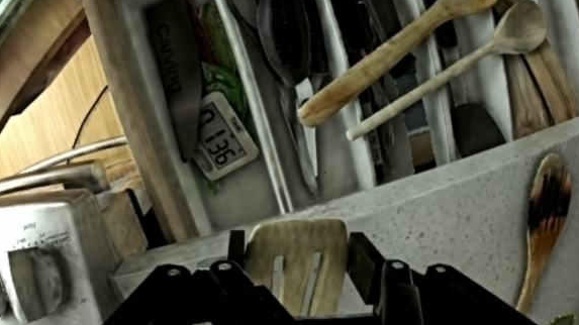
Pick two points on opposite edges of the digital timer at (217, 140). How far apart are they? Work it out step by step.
Actual size ≈ 6.9 cm
Edge pixels: (199, 111), (235, 168)
Apparent size = √((235 − 199)² + (168 − 111)²) = 67 px
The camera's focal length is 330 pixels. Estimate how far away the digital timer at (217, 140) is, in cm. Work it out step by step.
Distance from the camera = focal length × actual size ÷ apparent size = 330 × 6.9 ÷ 67 = 34.0 cm
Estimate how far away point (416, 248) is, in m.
0.21
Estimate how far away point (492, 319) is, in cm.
7.9
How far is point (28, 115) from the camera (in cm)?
108.6
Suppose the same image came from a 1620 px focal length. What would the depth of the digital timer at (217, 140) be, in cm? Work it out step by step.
Distance from the camera = focal length × actual size ÷ apparent size = 1620 × 6.9 ÷ 67 = 166.8 cm
